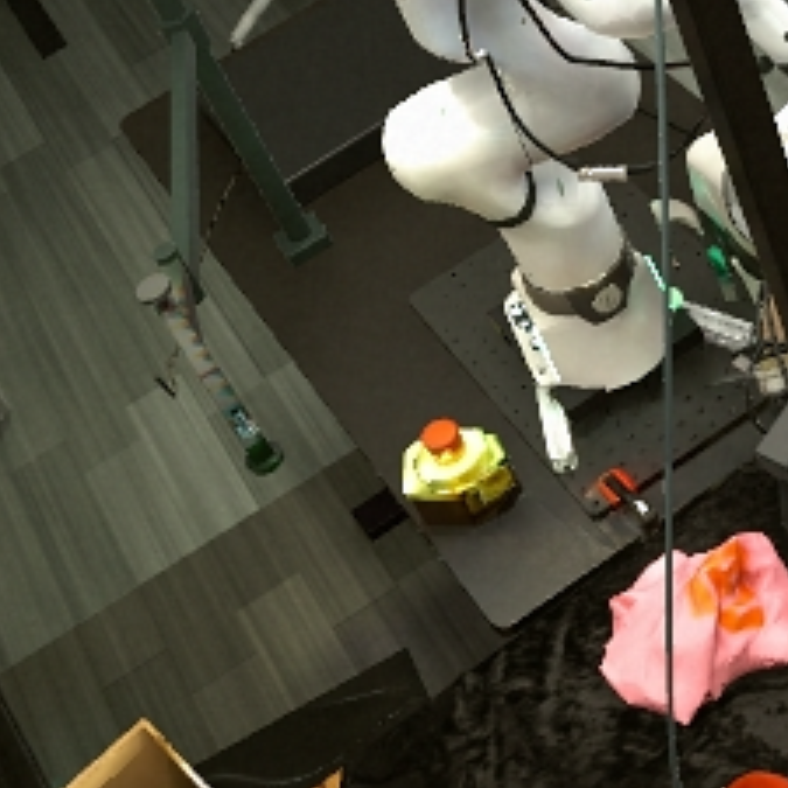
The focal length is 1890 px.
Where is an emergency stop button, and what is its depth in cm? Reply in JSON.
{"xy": [450, 488], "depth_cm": 196.7}
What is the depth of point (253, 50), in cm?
265.9
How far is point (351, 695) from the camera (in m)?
2.96
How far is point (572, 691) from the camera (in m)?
1.77
